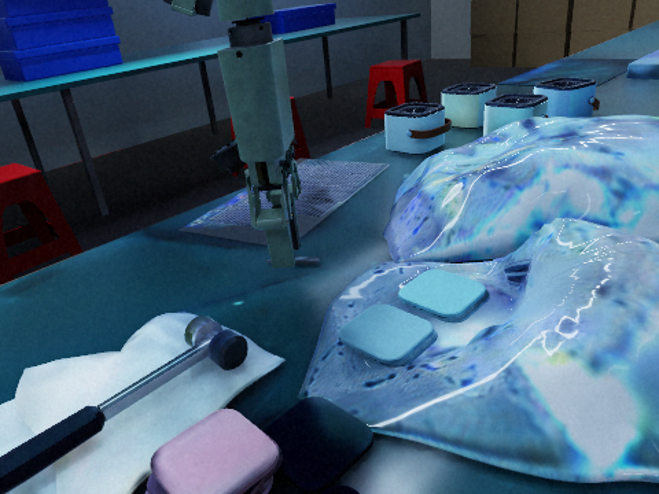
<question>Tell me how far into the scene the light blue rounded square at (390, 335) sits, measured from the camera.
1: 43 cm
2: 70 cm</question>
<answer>1: 43 cm</answer>
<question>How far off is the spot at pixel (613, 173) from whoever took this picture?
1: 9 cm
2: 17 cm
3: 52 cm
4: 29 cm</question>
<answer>3: 52 cm</answer>
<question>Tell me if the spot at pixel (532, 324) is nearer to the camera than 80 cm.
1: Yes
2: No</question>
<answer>1: Yes</answer>
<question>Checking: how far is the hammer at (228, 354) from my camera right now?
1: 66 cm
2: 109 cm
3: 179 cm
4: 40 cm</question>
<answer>4: 40 cm</answer>
